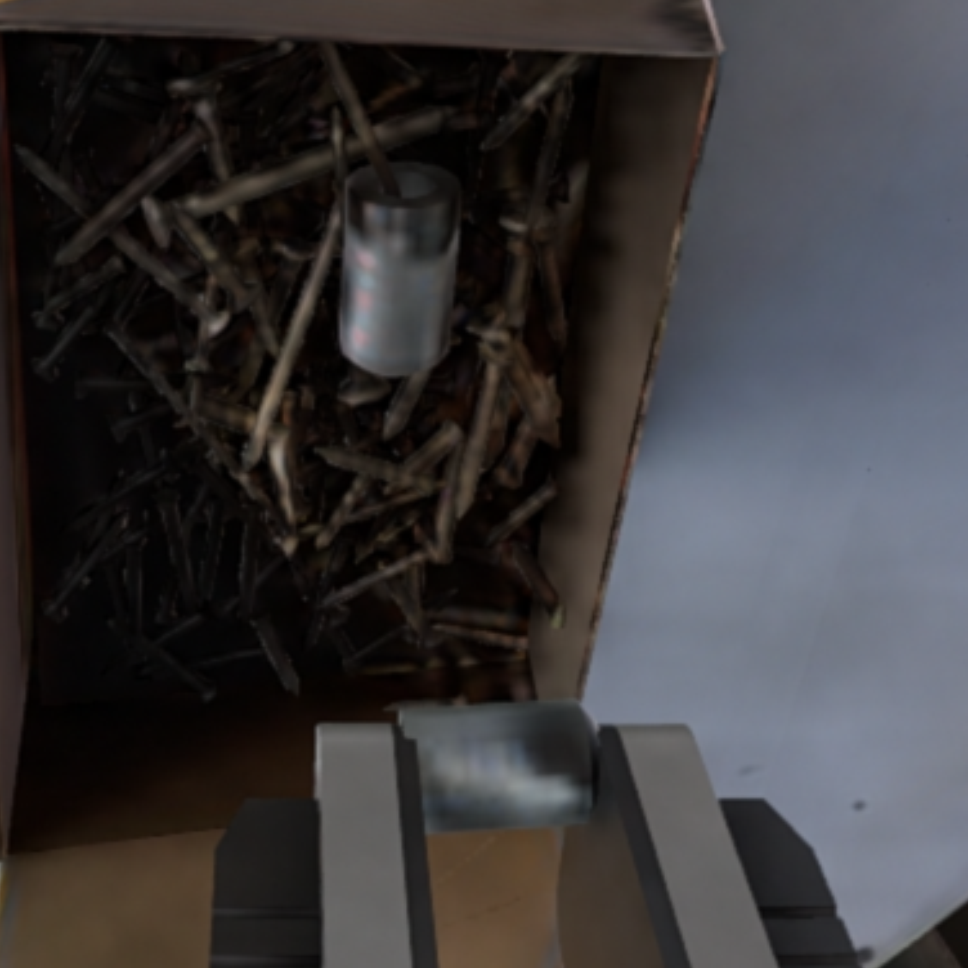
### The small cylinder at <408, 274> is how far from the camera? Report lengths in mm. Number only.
144

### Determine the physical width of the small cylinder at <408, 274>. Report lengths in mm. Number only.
10

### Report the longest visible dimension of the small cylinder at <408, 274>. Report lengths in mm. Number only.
19

